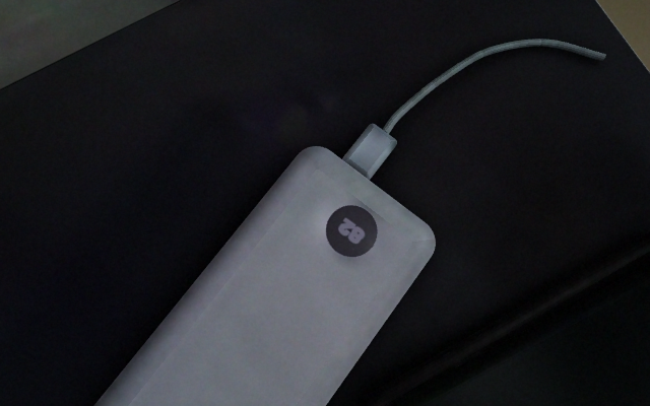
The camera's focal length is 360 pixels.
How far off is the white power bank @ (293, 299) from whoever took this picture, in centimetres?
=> Roughly 12.8 cm.
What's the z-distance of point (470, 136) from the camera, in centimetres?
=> Roughly 17.3 cm.
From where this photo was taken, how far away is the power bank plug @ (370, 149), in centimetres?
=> Roughly 14.9 cm.
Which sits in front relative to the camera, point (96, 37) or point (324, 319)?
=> Point (324, 319).
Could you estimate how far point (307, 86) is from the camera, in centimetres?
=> Roughly 17.2 cm.
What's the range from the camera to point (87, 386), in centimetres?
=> Roughly 15.0 cm.
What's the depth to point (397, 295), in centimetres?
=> Roughly 13.3 cm.
